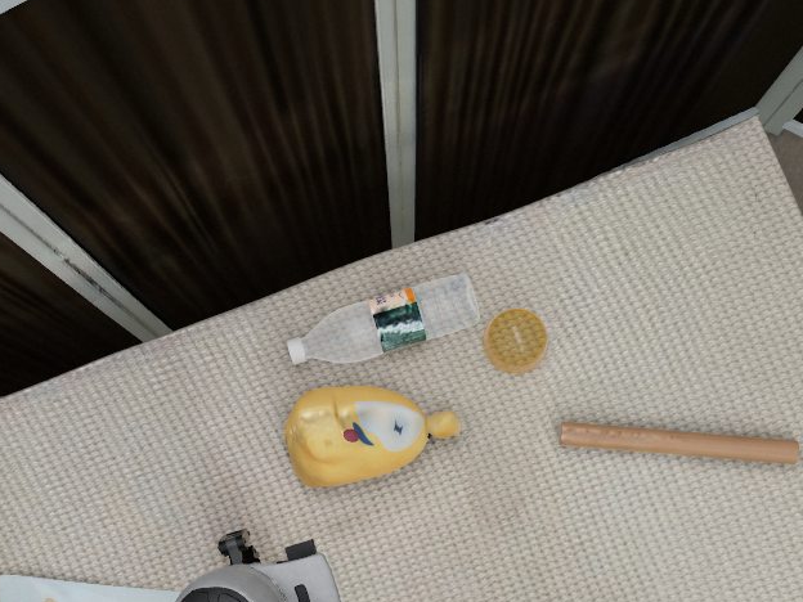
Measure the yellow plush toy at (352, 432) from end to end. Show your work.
Real span ≈ 19.8 cm
Edges: (285, 442), (459, 417)
Apparent span = sqrt((459 - 285)^2 + (442 - 417)^2) = 176 px
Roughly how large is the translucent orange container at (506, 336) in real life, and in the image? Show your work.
Real span ≈ 7.9 cm
Edges: (515, 308), (515, 374)
Apparent span = 374 - 308 = 66 px
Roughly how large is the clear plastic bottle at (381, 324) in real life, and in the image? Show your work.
Real span ≈ 20.7 cm
Edges: (302, 349), (476, 296)
Apparent span = sqrt((476 - 302)^2 + (349 - 296)^2) = 182 px
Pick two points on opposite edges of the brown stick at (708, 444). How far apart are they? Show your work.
Real span ≈ 26.8 cm
Edges: (558, 433), (798, 452)
Apparent span = sqrt((798 - 558)^2 + (452 - 433)^2) = 241 px
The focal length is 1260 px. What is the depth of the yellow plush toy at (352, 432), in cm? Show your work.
Distance from the camera = focal length * real span / apparent span = 1260 * 19.8 / 176 = 141.8 cm
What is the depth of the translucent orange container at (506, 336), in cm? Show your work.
Distance from the camera = focal length * real span / apparent span = 1260 * 7.9 / 66 = 150.8 cm
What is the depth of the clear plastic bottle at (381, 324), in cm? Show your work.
Distance from the camera = focal length * real span / apparent span = 1260 * 20.7 / 182 = 143.3 cm
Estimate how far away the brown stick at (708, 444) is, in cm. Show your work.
Distance from the camera = focal length * real span / apparent span = 1260 * 26.8 / 241 = 140.1 cm
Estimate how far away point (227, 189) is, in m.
1.43
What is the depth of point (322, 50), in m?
1.18
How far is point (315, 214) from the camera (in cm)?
168.8
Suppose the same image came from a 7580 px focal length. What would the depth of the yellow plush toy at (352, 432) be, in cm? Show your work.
Distance from the camera = focal length * real span / apparent span = 7580 * 19.8 / 176 = 852.8 cm
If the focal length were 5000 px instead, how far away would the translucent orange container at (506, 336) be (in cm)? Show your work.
Distance from the camera = focal length * real span / apparent span = 5000 * 7.9 / 66 = 598.5 cm
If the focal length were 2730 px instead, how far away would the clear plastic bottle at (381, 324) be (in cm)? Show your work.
Distance from the camera = focal length * real span / apparent span = 2730 * 20.7 / 182 = 310.5 cm
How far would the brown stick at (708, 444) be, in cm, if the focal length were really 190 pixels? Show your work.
Distance from the camera = focal length * real span / apparent span = 190 * 26.8 / 241 = 21.1 cm
